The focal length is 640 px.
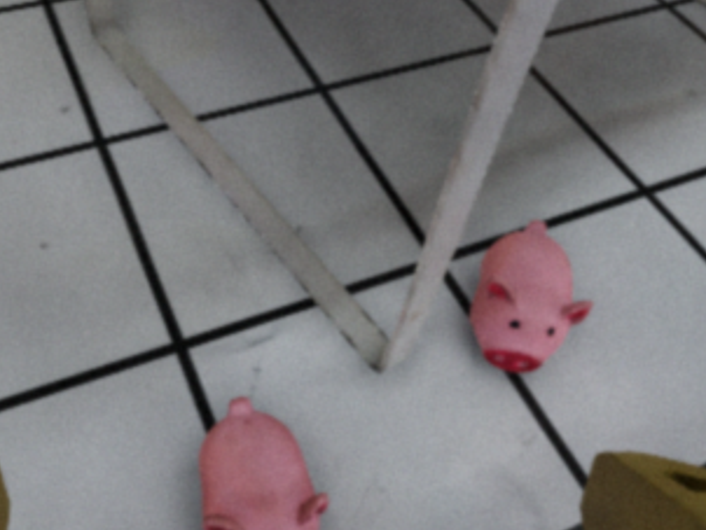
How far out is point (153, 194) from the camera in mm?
240

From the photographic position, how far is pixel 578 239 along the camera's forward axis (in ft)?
0.862

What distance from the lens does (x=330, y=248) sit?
0.240 metres

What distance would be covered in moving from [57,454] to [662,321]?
0.211 m

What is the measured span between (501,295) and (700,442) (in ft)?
0.261

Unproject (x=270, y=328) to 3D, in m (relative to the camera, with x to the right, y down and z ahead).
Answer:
(-0.029, 0.022, 0.216)

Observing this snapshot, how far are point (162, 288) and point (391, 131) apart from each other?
0.122 meters

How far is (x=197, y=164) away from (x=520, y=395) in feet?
0.483

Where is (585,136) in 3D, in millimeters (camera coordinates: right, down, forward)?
(97, -54, 298)

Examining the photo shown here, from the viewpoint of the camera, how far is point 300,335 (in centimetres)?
21.6

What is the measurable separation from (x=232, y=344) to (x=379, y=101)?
137mm

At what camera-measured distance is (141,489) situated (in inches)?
6.97

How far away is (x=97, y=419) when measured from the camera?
186 millimetres

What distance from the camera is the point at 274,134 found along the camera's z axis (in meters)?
0.270

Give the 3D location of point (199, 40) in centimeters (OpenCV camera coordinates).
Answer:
(-7.3, -10.4, 29.7)

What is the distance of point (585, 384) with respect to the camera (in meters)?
0.225

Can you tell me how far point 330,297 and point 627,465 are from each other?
0.476 ft

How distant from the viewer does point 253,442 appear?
0.543 ft
